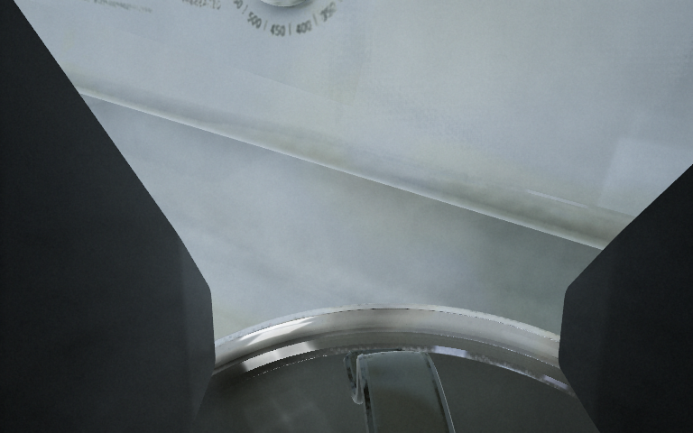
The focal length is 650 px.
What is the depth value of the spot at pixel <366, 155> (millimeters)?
The spot at pixel <366, 155> sits about 255 mm away.

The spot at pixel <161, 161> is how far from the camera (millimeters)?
Approximately 412 mm.

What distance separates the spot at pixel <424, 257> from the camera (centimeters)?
I'd estimate 32.1 cm.

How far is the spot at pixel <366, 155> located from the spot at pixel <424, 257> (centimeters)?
About 8.5 cm, straight-line.

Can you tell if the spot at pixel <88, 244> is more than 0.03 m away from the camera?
Yep.

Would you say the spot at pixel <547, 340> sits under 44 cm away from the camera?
Yep.

